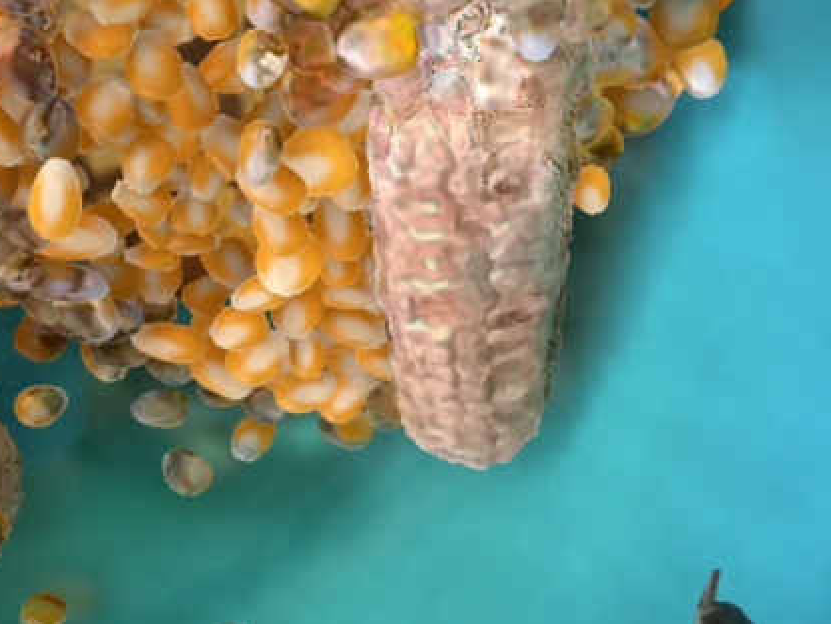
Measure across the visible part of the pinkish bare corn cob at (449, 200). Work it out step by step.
Actual size: about 3.0 cm
Opposite edges: (370, 190), (571, 216)
Apparent size = sqrt((571 - 370)^2 + (216 - 190)^2) = 203 px
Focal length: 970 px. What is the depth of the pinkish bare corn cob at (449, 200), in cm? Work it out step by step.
Distance from the camera = focal length * actual size / apparent size = 970 * 3.0 / 203 = 14.3 cm
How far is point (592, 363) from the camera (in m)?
0.18
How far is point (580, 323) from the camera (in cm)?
18.8
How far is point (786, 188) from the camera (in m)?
0.15
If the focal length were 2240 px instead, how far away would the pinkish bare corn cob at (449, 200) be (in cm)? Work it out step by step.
Distance from the camera = focal length * actual size / apparent size = 2240 * 3.0 / 203 = 33.1 cm
